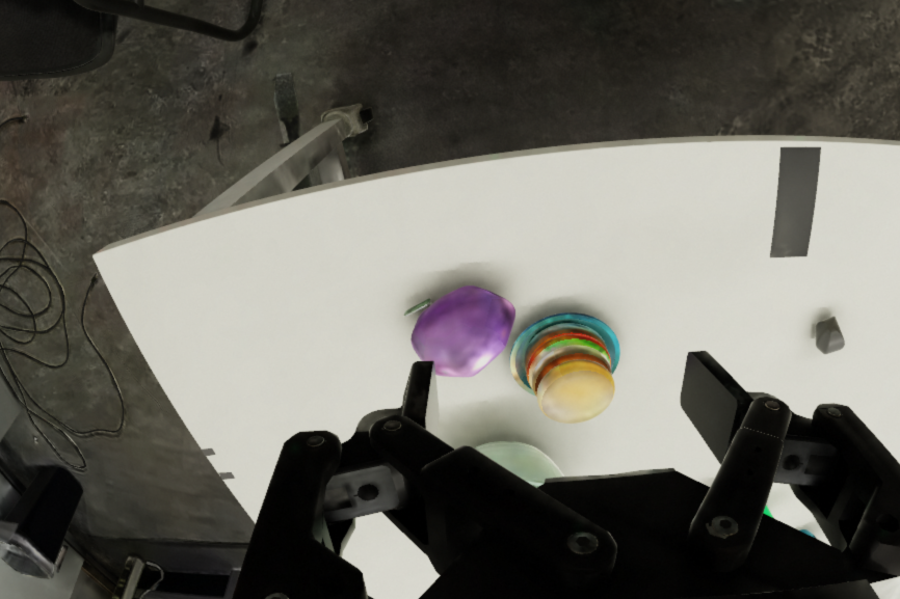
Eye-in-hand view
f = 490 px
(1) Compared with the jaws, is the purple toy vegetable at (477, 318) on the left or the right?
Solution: left
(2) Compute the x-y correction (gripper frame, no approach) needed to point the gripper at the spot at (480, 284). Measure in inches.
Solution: left 0.9, down 1.5
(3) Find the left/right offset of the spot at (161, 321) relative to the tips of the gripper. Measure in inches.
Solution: left 12.8
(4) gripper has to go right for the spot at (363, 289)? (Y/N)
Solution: N
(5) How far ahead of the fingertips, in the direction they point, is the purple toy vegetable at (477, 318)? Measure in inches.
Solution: 7.3
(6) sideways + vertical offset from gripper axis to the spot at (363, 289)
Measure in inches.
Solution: left 4.7, down 1.6
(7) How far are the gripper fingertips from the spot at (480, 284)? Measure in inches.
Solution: 9.3
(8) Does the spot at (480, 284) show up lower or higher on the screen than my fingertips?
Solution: higher
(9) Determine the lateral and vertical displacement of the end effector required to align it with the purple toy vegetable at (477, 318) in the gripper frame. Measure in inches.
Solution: left 1.0, down 2.0
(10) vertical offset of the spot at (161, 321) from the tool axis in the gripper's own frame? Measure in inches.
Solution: down 2.7
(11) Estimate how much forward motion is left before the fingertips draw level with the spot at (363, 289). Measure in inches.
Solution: 9.0
